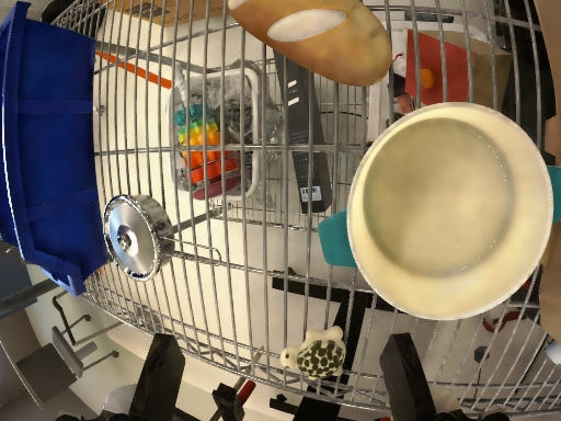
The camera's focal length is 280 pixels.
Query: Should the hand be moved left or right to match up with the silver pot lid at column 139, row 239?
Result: left
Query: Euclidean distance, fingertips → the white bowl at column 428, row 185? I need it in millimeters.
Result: around 141 mm
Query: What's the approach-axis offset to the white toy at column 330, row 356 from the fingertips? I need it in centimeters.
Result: around 5.5 cm
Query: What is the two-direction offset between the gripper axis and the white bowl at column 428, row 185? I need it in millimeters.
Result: 105 mm to the right / 27 mm up
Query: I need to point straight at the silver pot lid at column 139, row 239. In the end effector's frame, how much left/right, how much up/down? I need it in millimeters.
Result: 146 mm to the left / 56 mm down
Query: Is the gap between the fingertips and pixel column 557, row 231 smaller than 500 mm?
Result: yes
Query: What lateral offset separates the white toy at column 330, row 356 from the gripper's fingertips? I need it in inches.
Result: 1.7 in to the right
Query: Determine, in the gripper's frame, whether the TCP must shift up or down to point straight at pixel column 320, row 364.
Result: down
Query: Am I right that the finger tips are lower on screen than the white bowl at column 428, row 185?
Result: yes
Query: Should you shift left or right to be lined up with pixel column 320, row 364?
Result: right
